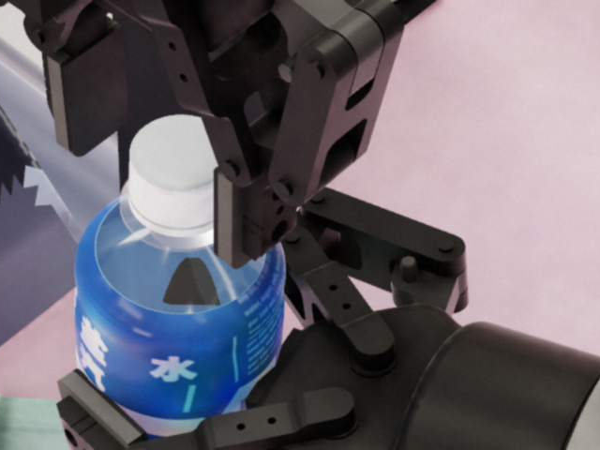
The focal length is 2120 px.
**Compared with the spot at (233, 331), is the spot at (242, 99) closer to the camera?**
Yes.

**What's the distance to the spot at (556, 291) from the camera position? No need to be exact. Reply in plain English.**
As far as I can tell, the spot at (556, 291) is 84cm from the camera.

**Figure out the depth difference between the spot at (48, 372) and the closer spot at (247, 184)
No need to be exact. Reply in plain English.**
The front-to-back separation from the spot at (247, 184) back to the spot at (48, 372) is 26cm.

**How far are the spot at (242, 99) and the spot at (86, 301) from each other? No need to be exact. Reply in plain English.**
Straight-line distance, the spot at (242, 99) to the spot at (86, 301): 11cm.

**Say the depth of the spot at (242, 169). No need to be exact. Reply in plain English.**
The spot at (242, 169) lies at roughly 53cm from the camera.

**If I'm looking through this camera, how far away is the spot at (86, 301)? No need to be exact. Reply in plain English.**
The range from the camera to the spot at (86, 301) is 61cm.

